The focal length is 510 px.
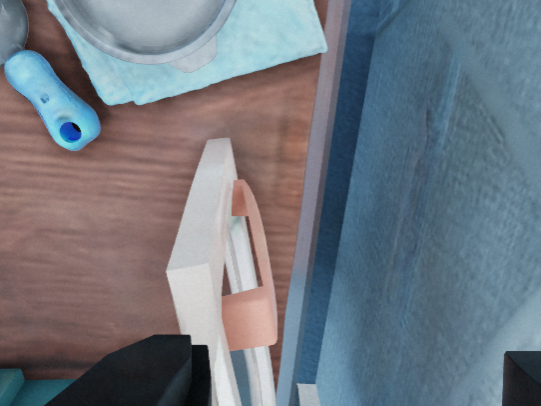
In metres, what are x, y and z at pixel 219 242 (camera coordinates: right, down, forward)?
(-0.017, 0.013, 0.167)

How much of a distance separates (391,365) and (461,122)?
0.19 meters

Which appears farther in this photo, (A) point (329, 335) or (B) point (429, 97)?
(A) point (329, 335)

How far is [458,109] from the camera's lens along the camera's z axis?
29.8 centimetres

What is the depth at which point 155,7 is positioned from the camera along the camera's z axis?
18.5 centimetres

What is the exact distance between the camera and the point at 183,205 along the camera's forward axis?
0.28m

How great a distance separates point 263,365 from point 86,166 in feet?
0.47

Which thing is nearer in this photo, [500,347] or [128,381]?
[128,381]

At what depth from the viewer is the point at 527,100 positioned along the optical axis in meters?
0.24

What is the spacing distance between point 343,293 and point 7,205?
34.2 centimetres

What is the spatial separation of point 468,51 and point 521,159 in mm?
82

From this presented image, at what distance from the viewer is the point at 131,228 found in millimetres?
283

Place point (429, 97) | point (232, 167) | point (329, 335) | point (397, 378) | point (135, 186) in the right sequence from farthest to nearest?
point (329, 335)
point (397, 378)
point (429, 97)
point (135, 186)
point (232, 167)

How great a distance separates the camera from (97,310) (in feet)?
1.00

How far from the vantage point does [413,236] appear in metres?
0.35

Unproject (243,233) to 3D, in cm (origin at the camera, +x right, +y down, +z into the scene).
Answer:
(-1.4, 1.5, 26.0)

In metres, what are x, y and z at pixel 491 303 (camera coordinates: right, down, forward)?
(0.115, 0.052, 0.262)

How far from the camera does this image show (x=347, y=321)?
19.77 inches

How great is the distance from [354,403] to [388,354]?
0.10 meters

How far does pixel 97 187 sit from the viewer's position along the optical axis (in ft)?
0.89

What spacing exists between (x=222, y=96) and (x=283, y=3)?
0.178 ft

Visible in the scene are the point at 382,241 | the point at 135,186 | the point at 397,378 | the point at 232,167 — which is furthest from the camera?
the point at 382,241
